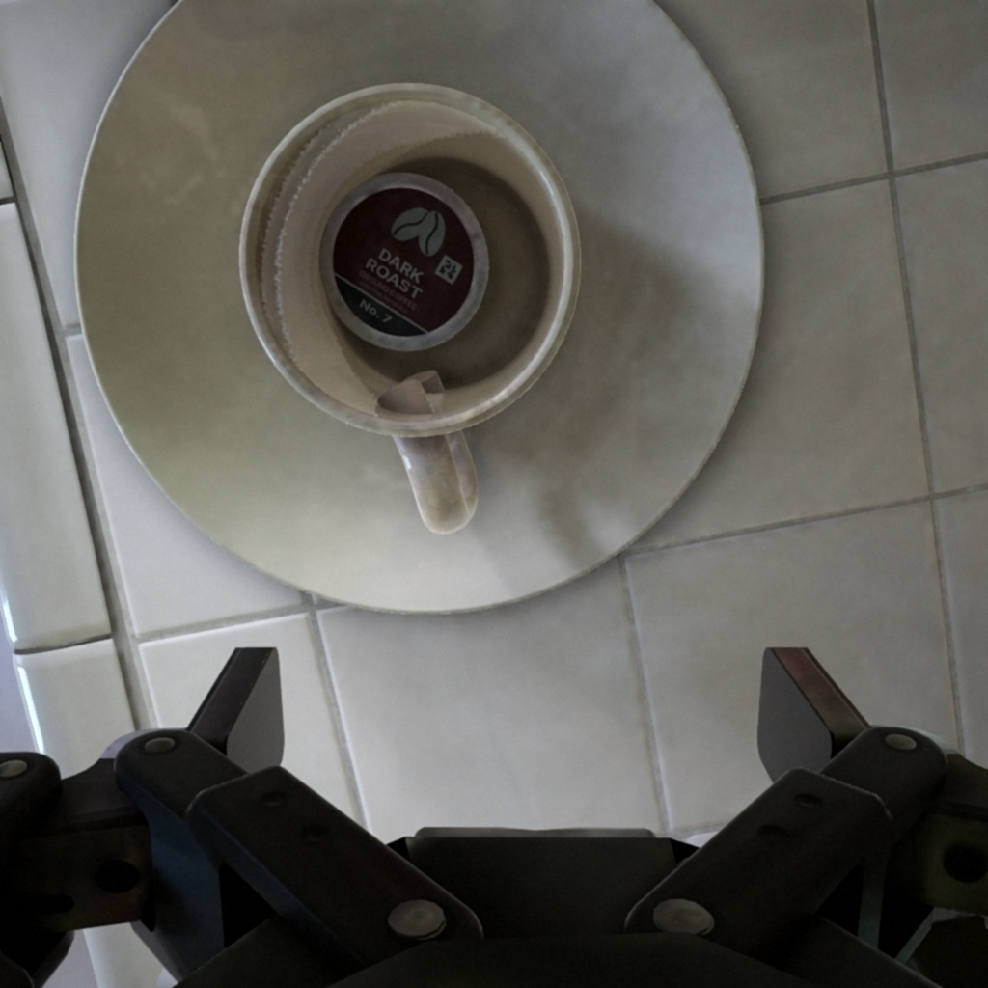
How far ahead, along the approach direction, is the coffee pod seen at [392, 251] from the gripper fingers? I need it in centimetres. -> 11.8cm.
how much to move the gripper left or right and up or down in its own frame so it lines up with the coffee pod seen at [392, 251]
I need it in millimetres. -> Left: 34mm, then up: 75mm.
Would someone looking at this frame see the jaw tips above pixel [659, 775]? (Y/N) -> Y.
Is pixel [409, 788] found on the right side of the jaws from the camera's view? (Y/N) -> N.
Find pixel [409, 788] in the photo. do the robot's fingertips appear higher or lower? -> Higher.
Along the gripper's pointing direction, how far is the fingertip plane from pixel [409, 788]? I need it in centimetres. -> 16.5cm.
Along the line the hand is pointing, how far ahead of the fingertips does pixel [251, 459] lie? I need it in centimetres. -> 15.9cm.
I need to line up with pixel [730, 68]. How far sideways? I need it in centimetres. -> Right: 7.3cm.
